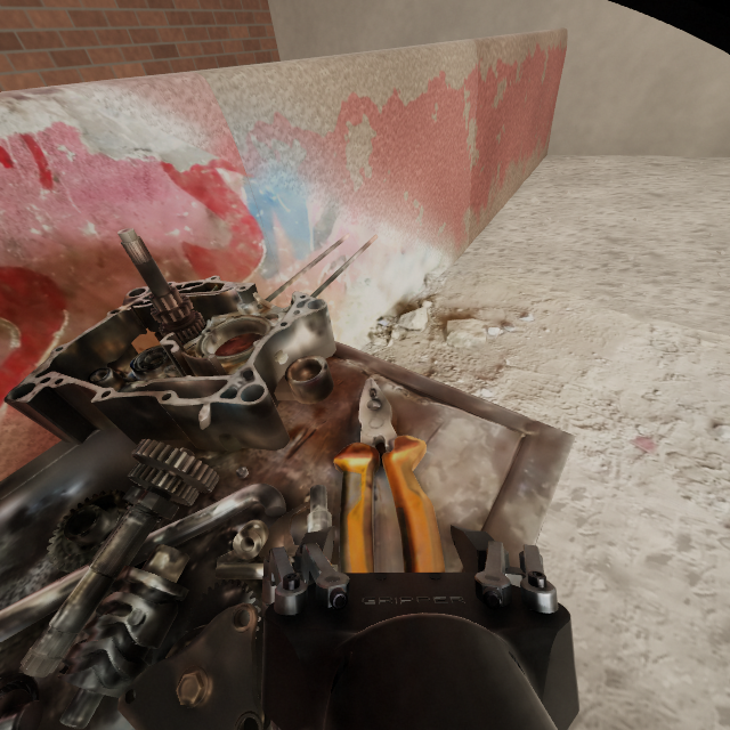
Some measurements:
Operator: For the log: distance between the long steel bar at (220, 513) and the point at (21, 674)?
A: 11.4 cm
B: 2.4 cm
C: 5.2 cm
D: 1.1 cm
Robot: A: 11.4 cm
Operator: what's the gap in depth from the metal shift drum at (123, 640) to the orange handled pliers at (413, 449)
A: 12.2 cm
B: 19.6 cm
C: 7.5 cm
Robot: C: 7.5 cm
Operator: distance from camera to the steel gear shaft at (127, 536)?
A: 20.9 cm
B: 37.5 cm
C: 11.7 cm
D: 67.2 cm
Robot: A: 20.9 cm
